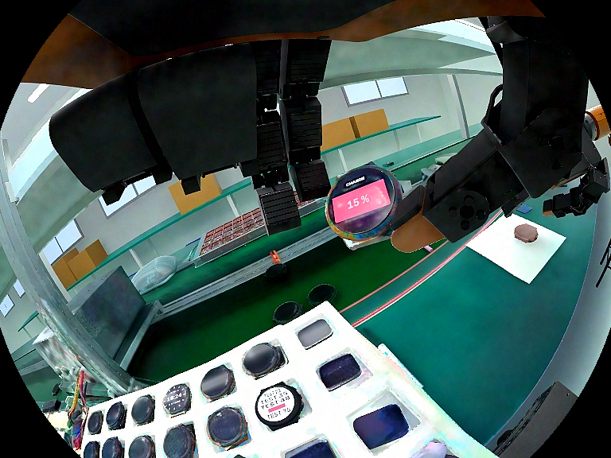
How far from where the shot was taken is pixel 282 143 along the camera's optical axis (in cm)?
13.0

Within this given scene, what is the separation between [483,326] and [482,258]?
144 mm

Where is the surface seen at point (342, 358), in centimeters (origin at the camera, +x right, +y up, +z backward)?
(4.3, -15.1, -22.5)

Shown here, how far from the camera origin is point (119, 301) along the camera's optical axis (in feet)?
1.326

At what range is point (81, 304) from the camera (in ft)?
0.933

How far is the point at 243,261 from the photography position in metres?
0.662

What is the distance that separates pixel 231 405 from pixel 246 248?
585mm

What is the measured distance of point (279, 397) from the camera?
7.37 inches

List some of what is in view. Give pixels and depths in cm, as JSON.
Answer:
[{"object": "white paper sheet", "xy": [499, 243], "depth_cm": 30.0}, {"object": "dark rounded rectangle", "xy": [337, 377], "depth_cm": 20.4}, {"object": "grey conveyor rail", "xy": [266, 261], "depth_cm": 60.0}, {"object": "watch", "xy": [359, 199], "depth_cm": 13.7}]

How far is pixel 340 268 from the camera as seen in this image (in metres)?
0.458

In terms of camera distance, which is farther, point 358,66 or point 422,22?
point 358,66

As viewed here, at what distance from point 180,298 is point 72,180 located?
1.529 feet

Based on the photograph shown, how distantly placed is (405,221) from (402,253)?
14.33 inches

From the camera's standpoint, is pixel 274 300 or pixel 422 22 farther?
pixel 274 300

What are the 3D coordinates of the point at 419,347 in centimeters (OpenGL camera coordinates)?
(14.5, -15.1, -22.7)

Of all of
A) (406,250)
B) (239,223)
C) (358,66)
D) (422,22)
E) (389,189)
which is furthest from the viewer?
(239,223)

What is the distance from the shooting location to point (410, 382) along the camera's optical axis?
16.2 cm

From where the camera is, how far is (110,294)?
0.380 m
